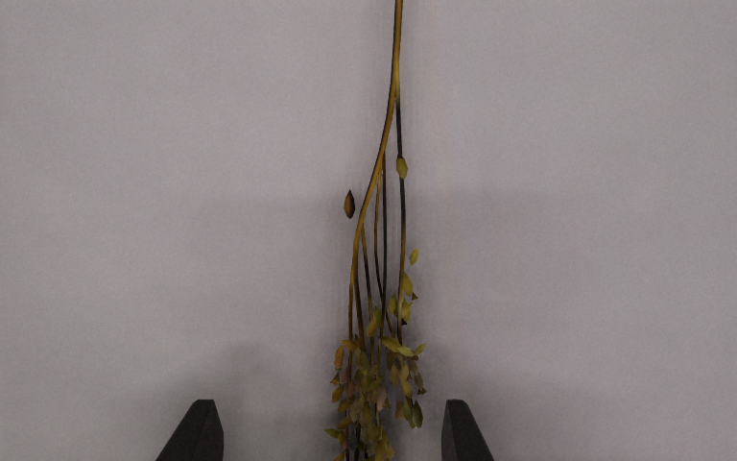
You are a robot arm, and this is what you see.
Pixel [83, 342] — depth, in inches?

It's 5.6 in away.

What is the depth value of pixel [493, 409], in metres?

It's about 0.148 m away.

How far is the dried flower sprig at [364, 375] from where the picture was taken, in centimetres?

Roughly 13.7 cm.

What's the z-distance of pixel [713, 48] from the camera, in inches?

Somewhere near 4.9 in.

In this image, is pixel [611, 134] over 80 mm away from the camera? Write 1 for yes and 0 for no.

1

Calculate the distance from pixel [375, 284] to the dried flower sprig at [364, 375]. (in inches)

I'd say 0.7 in.

